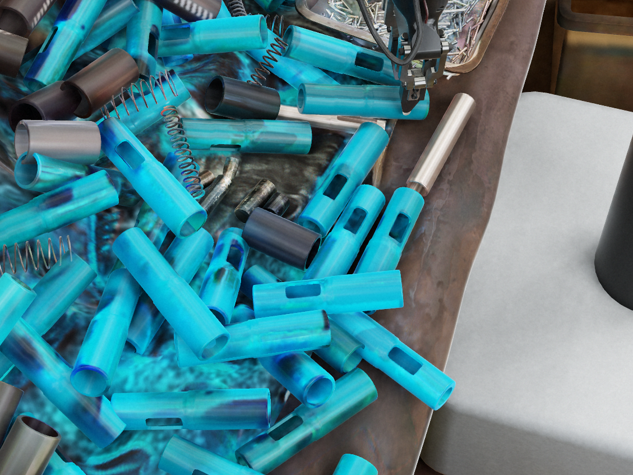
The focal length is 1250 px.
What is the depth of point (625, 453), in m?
1.342
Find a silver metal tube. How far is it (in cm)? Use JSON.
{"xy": [456, 108], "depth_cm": 111.8}
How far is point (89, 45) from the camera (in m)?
1.076
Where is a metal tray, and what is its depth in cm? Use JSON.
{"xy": [496, 18], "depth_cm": 116.6}
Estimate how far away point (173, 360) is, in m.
0.955
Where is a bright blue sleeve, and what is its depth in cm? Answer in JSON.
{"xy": [353, 290], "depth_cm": 96.9}
